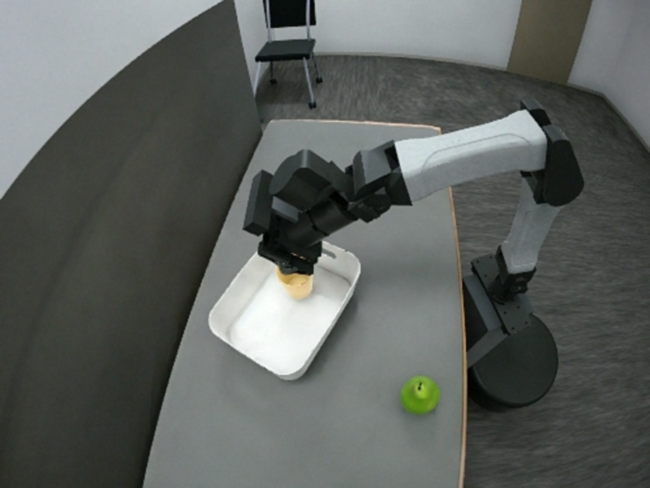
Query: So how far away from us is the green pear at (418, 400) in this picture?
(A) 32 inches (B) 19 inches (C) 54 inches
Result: B
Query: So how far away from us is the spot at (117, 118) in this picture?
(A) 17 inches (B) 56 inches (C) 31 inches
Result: A
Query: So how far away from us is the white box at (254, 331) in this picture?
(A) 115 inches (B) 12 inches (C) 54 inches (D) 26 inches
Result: D
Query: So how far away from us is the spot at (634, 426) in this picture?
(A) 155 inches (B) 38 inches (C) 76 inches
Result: B
